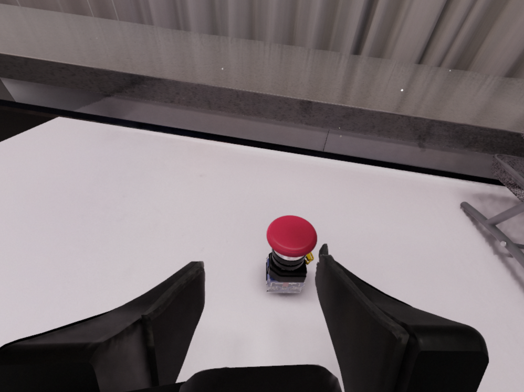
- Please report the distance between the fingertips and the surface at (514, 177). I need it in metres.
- 0.344 metres from the fingertips.
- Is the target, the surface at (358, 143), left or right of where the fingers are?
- Right for the surface at (358, 143).
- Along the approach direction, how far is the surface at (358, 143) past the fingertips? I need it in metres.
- Close to 0.278 metres.
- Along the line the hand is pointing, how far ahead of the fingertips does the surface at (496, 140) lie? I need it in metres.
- 0.216 metres forward.
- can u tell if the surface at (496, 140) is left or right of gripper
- From what I can see, right.
